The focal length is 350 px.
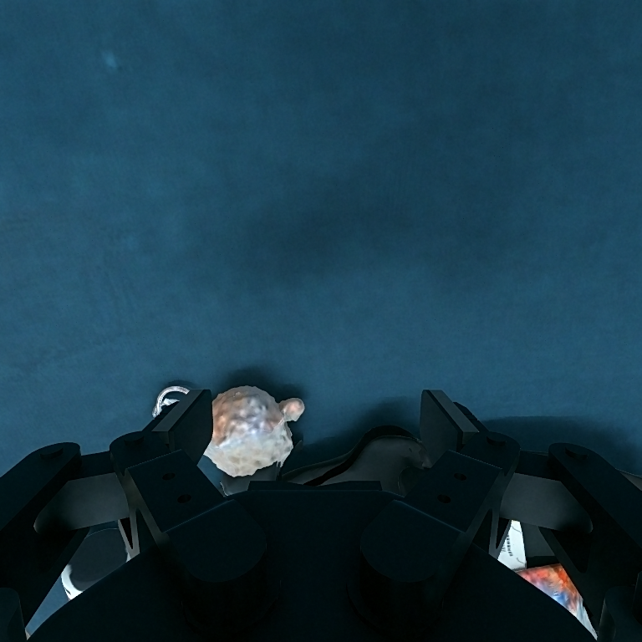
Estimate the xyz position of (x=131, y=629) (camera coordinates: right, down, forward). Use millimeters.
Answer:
(-27, 44, 50)

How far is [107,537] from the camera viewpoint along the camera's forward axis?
0.977 ft

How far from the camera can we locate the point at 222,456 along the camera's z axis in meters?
0.219

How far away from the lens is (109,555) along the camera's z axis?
0.284 meters

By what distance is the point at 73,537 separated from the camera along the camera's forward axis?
8.9cm

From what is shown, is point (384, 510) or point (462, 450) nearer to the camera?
point (384, 510)

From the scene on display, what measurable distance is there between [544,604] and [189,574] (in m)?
0.053

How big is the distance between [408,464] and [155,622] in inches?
7.61

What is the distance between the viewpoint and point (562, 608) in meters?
0.054

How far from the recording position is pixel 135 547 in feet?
0.264

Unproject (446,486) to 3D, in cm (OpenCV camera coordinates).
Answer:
(2.5, 3.4, 7.1)

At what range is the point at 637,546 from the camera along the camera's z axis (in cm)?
6.3

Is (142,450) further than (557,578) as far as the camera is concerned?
No

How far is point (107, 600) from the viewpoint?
0.054 m

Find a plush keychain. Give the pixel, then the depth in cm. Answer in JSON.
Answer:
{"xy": [241, 422], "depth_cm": 21.3}

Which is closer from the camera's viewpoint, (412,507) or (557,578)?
(412,507)

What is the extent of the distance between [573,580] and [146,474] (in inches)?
3.94
